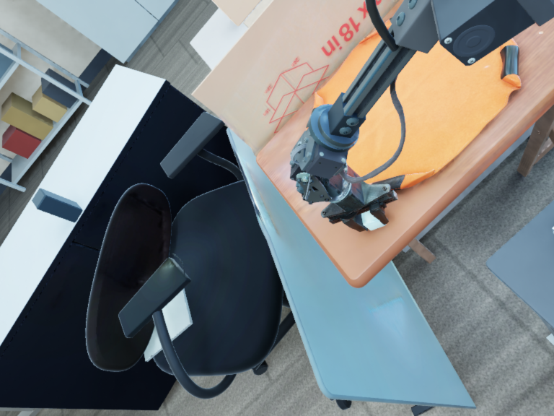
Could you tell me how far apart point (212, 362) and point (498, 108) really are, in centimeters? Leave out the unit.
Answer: 77.2
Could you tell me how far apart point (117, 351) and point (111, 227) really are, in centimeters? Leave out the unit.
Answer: 30.2
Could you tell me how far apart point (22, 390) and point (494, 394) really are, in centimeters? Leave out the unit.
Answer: 137.7
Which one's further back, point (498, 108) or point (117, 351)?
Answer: point (117, 351)
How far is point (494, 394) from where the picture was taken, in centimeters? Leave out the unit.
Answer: 103.9
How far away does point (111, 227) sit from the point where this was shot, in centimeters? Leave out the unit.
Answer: 107.4
